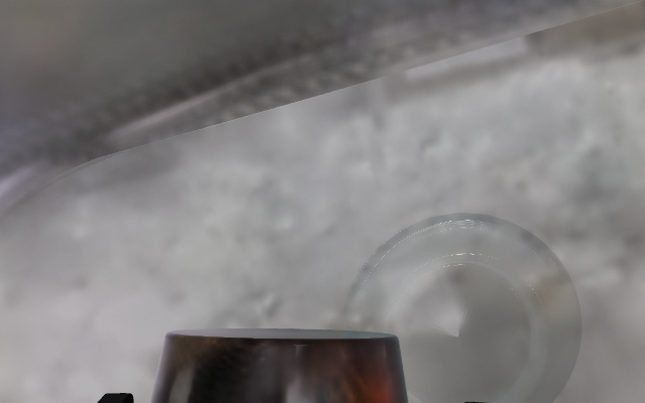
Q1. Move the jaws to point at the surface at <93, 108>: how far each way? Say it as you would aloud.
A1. Eight centimetres left, then nine centimetres up.

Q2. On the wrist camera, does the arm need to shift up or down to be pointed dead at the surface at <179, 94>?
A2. Up.

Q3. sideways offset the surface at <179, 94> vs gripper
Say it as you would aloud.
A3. Five centimetres left.

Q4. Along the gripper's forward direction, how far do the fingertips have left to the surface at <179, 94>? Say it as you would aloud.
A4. Seven centimetres.

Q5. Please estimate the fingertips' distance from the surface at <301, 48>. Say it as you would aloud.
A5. Fourteen centimetres.

